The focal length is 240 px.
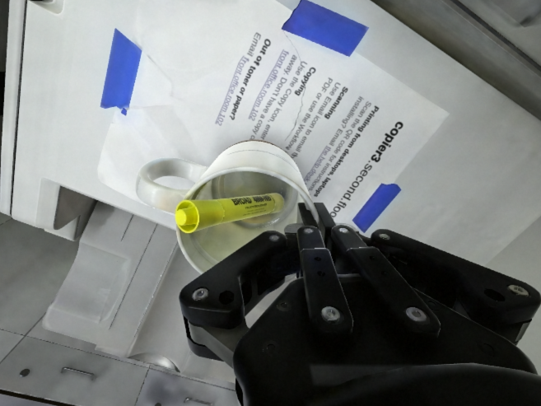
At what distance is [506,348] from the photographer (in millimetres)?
72

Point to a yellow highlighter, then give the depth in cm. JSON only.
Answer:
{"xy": [270, 204], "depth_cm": 20.5}

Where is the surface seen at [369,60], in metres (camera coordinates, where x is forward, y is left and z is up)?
(0.214, -0.085, 0.123)

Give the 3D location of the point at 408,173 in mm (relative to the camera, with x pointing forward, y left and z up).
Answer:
(262, -144, 31)

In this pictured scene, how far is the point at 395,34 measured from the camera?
0.21 metres

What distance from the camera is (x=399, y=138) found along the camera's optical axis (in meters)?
0.24

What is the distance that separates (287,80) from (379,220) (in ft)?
0.60

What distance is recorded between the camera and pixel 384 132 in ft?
0.79

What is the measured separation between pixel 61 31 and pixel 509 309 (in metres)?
0.32

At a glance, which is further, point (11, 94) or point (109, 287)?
point (109, 287)

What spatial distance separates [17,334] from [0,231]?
56.5 cm

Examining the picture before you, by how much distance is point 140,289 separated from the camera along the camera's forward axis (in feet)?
1.17

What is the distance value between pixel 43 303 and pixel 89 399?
16.98 inches

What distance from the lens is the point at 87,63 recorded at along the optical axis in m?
0.20

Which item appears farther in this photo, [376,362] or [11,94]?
[11,94]

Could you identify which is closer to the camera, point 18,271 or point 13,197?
point 13,197

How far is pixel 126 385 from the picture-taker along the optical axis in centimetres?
86.3

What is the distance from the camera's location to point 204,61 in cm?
20.6
